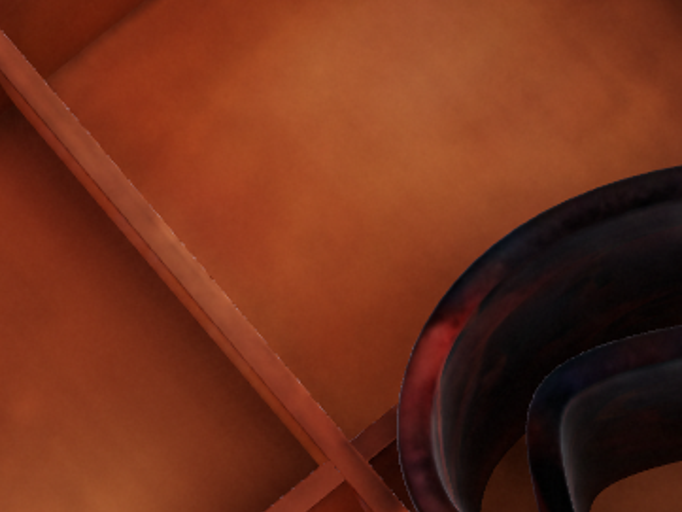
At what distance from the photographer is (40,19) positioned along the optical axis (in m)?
0.548

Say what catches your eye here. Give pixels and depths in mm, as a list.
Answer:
- black coiled strip (607, 282): 506 mm

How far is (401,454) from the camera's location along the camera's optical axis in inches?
18.66

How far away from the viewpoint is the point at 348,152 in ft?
1.833

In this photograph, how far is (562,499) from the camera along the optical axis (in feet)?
1.567

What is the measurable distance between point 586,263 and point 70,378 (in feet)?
0.307

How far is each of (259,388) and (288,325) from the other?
0.90 inches

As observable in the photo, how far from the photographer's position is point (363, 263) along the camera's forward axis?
21.83 inches

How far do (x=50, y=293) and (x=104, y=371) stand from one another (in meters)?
0.014

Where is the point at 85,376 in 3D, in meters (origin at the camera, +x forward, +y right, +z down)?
(0.555, -0.036, 0.017)

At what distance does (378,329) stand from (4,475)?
0.185ft

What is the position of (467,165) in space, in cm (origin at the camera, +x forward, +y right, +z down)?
(55.6, 1.8, -1.3)

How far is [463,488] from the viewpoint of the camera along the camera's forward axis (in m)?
0.518

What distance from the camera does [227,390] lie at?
0.552 m

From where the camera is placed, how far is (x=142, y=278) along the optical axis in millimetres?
558
